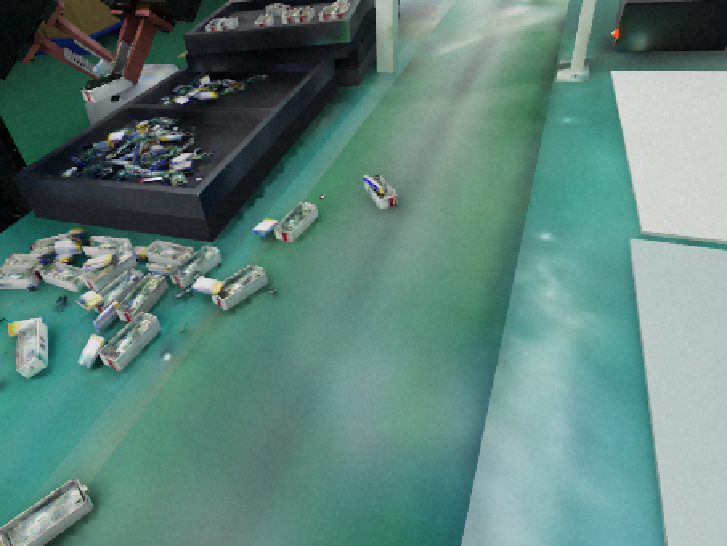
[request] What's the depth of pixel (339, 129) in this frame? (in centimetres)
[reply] About 78.3 centimeters.
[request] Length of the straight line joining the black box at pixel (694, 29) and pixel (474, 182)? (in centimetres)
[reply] Around 51.0 centimeters.
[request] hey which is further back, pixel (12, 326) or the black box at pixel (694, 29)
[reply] My answer is the black box at pixel (694, 29).
